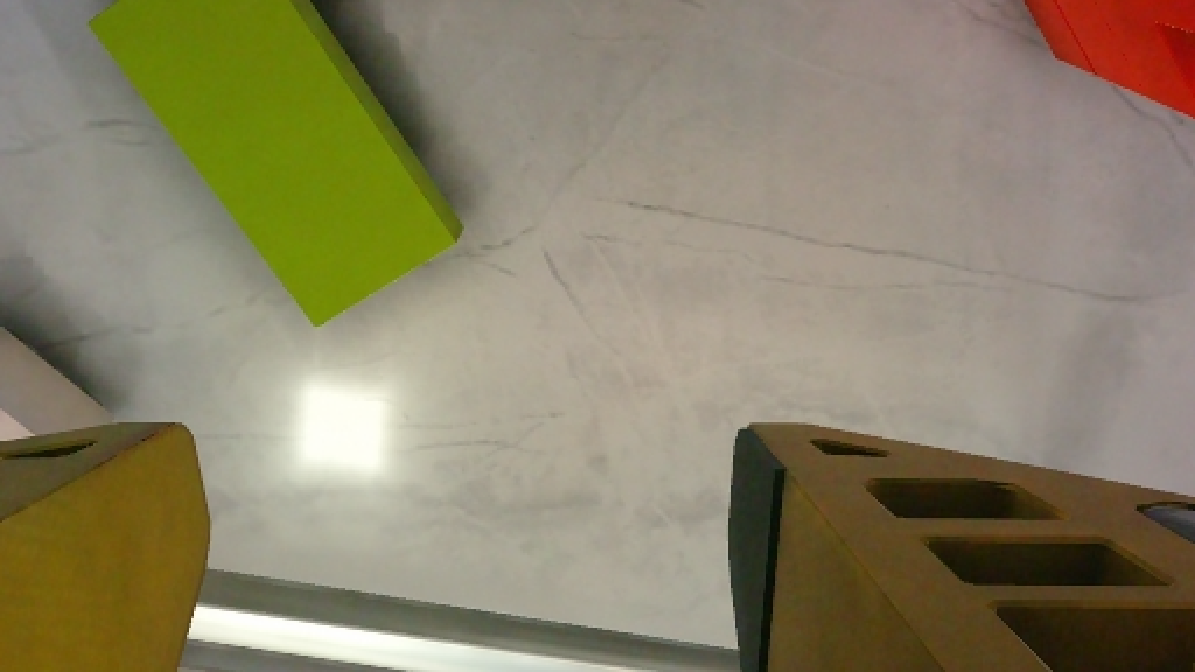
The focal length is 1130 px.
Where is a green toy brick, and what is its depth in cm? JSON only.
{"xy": [379, 220], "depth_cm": 19.9}
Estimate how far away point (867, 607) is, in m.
0.058
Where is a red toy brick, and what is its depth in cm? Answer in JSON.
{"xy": [1046, 15], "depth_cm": 18.6}
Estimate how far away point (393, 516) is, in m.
0.238
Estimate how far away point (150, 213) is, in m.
0.215
